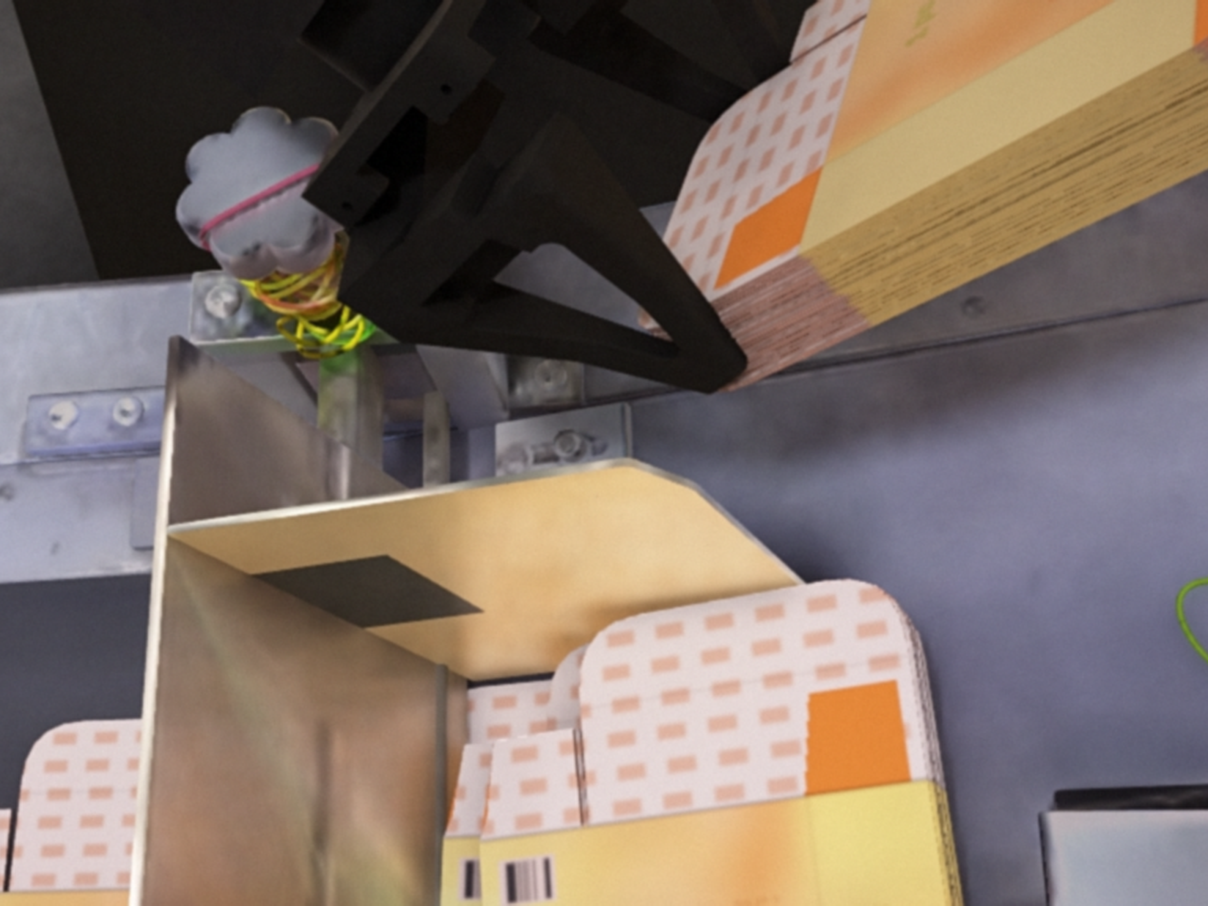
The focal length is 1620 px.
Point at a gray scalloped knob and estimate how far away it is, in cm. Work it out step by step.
Location: (243, 233)
Endpoints: (245, 113), (289, 339)
Apparent size = √((289 − 245)² + (339 − 113)²) = 230 px
Actual size ≈ 6.4 cm
Distance from the camera = focal length × actual size / apparent size = 1620 × 6.4 / 230 = 45.1 cm
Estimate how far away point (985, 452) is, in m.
0.49
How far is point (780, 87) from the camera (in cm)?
41.1
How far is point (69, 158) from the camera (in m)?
1.21
